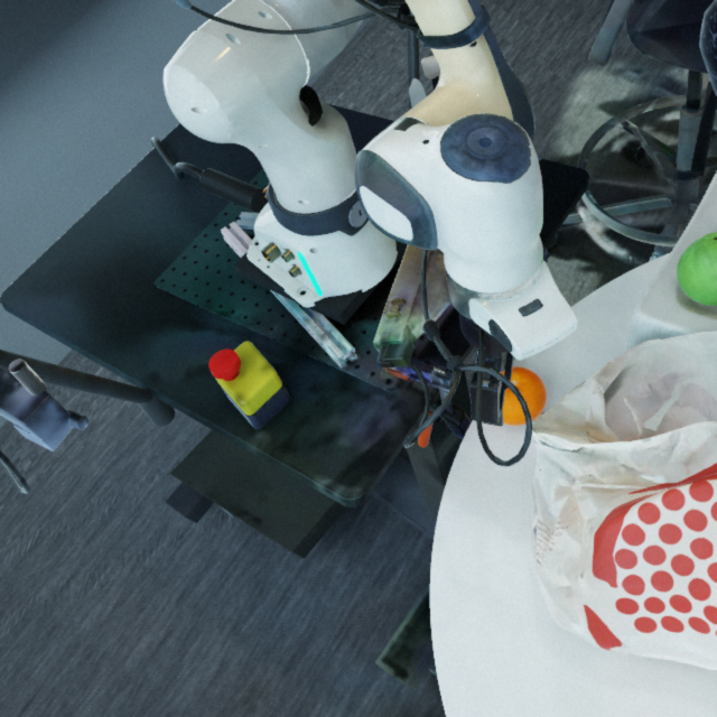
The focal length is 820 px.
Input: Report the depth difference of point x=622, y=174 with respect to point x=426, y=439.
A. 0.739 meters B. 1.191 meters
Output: B
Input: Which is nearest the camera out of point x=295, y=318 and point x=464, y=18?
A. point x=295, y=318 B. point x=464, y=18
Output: B
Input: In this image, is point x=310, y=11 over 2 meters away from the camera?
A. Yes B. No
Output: B
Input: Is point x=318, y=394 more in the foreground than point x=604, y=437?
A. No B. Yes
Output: A
